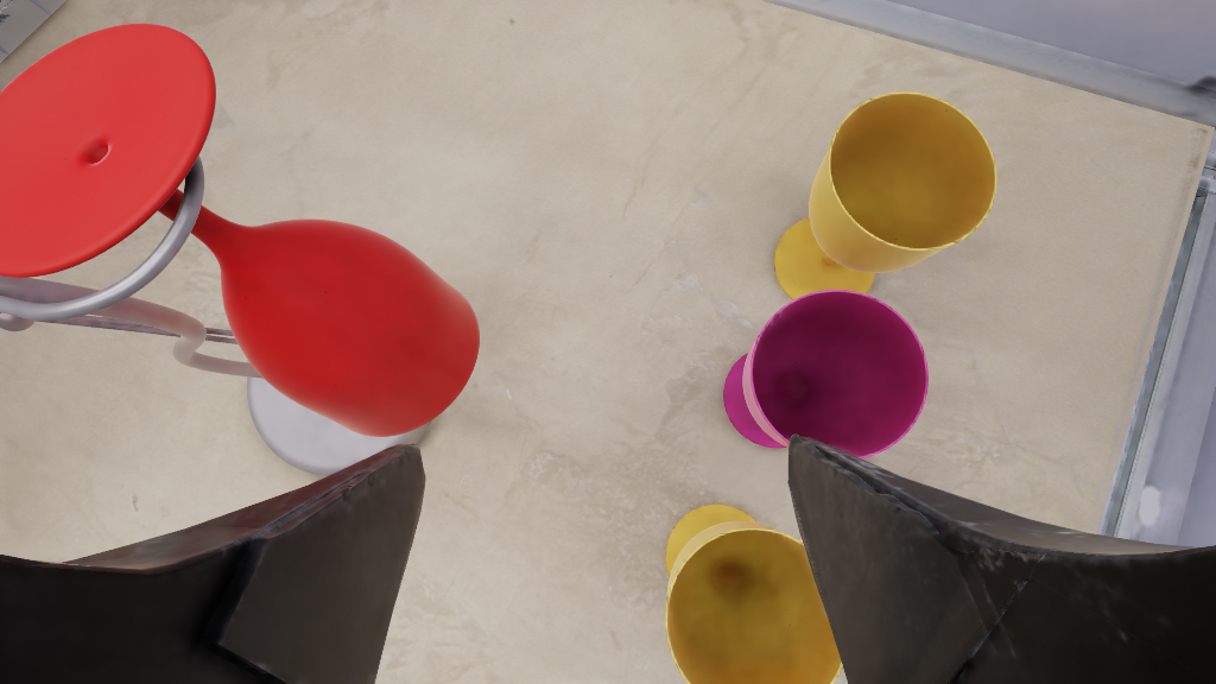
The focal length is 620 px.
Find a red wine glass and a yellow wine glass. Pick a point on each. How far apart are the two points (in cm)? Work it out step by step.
Red wine glass: at (394, 331), depth ≈ 24.1 cm
Yellow wine glass: at (928, 182), depth ≈ 36.8 cm
Offset across the image ≈ 28.5 cm
Depth offset = 36.8 − 24.1 = 12.7 cm
Distance = √(offset across the image² + depth offset²) = √(28.5² + 12.7²) = 31.2 cm
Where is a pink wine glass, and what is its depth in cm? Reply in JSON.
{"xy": [783, 386], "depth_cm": 40.4}
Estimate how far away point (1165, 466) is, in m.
0.46
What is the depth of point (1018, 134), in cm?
48.2
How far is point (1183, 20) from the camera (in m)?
0.45
